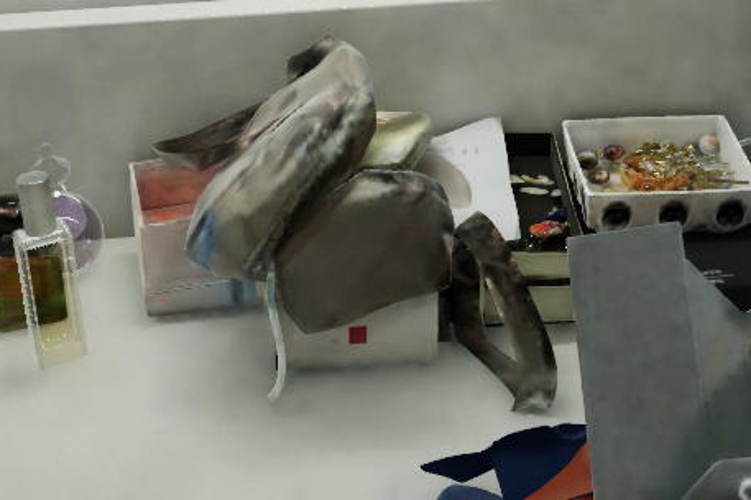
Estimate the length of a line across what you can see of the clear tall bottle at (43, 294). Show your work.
Physical span ≈ 3.2 cm
Edges: (23, 298), (78, 289)
Span in pixels = √((78 - 23)² + (298 - 289)²) = 56 px
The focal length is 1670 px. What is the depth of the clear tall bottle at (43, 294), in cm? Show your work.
Distance = focal length × physical span / span in pixels = 1670 × 3.2 / 56 = 95.4 cm
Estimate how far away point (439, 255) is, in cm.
94.4
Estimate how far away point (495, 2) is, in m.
1.061
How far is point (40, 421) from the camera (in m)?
0.942
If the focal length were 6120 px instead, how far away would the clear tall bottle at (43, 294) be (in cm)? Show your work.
Distance = focal length × physical span / span in pixels = 6120 × 3.2 / 56 = 349.7 cm
